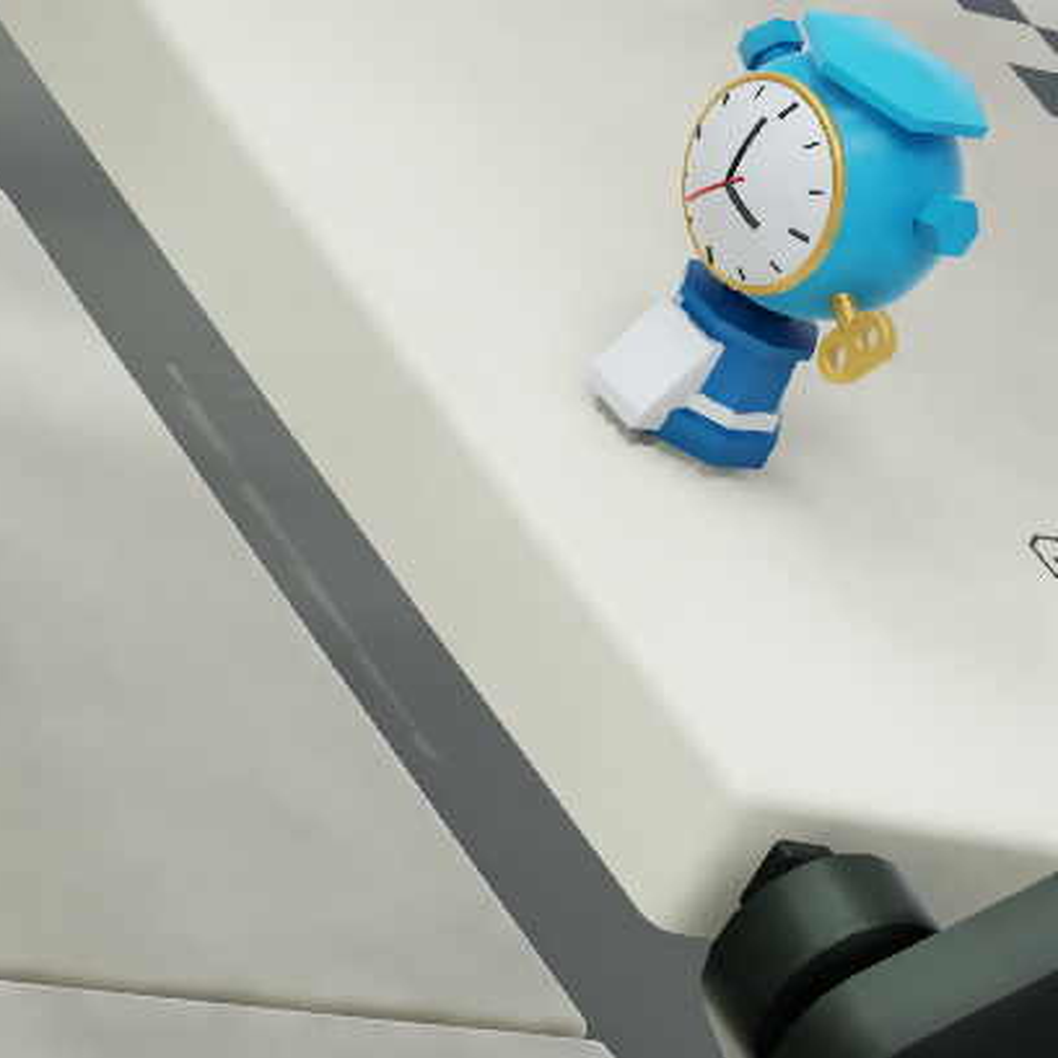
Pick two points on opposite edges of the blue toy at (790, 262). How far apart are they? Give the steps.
Real size ≈ 5.1 cm
Endpoints: (686, 453), (912, 40)
Size in pixels = √((912 − 686)² + (453 − 40)²) = 471 px
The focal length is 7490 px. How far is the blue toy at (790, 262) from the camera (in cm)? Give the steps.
Depth = focal length × real size ÷ size in pixels = 7490 × 5.1 ÷ 471 = 81.1 cm
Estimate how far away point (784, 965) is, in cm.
76.4
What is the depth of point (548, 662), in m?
0.794
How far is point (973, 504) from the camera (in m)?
0.856
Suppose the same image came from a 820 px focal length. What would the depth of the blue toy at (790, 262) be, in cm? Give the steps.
Depth = focal length × real size ÷ size in pixels = 820 × 5.1 ÷ 471 = 8.9 cm
